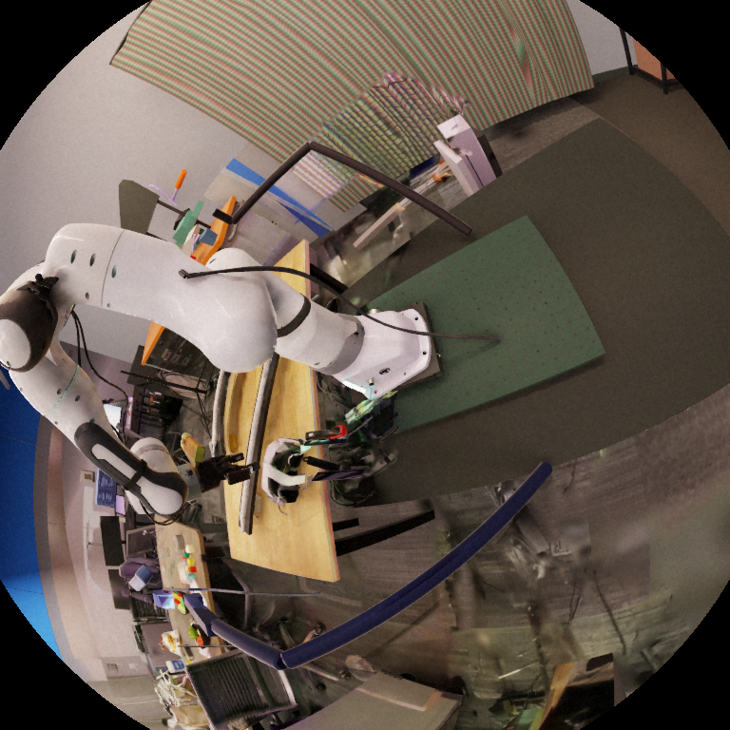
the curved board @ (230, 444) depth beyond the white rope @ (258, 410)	5.4 in
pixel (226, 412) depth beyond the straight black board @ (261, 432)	7.4 in
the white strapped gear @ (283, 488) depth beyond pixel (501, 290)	7.5 in
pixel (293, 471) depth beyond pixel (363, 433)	4.7 in
